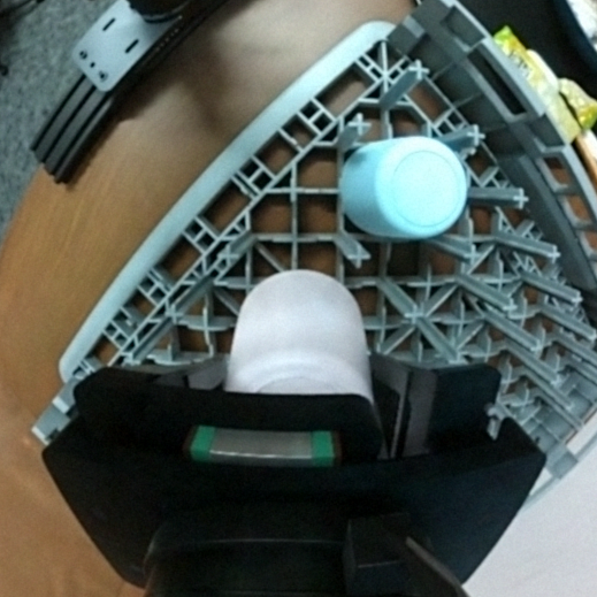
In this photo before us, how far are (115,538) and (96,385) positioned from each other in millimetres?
39

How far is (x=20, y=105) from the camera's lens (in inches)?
33.13

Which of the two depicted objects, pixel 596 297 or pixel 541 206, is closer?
pixel 541 206

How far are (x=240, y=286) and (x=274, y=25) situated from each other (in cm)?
23.1

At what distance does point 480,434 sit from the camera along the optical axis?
0.259ft

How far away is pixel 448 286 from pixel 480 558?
0.250 m

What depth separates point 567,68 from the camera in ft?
0.694

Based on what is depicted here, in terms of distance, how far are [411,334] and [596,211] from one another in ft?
0.656

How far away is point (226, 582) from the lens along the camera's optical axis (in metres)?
0.034

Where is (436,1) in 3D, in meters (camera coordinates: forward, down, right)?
(0.133, -0.182, 0.089)

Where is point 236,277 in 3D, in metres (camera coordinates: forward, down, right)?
(0.281, -0.017, -0.053)

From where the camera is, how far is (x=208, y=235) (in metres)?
0.275

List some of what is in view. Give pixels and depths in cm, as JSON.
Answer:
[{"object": "light blue cup", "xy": [379, 192], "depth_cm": 16.5}, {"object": "grey dishwasher rack", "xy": [444, 45], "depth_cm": 16.8}, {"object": "light brown wooden stick", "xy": [588, 153], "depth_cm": 22.0}]

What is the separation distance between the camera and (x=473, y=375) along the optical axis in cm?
7.6

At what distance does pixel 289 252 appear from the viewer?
0.917ft

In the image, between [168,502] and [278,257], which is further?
[278,257]

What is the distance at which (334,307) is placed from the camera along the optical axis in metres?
0.152
